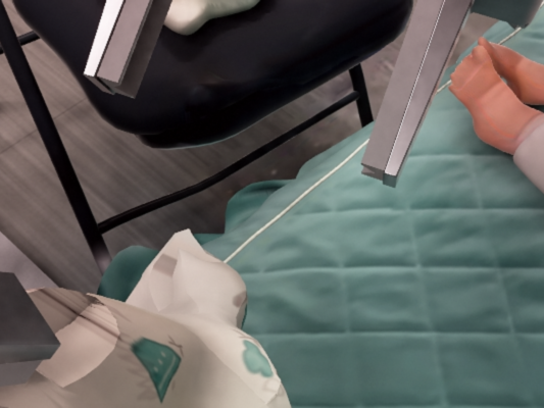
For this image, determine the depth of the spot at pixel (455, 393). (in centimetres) roughly 45.3 centimeters
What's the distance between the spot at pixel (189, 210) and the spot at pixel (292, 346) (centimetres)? roughly 85.2 centimeters
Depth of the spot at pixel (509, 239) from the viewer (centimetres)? roughly 51.7 centimeters
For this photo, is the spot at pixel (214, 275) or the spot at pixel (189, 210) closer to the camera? the spot at pixel (214, 275)
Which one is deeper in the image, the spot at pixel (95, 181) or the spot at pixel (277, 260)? the spot at pixel (95, 181)
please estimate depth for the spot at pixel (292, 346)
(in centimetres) roughly 46.8 centimeters
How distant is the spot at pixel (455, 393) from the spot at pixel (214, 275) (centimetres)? roughly 24.3 centimeters
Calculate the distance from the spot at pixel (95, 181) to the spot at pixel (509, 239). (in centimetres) roughly 92.3 centimeters
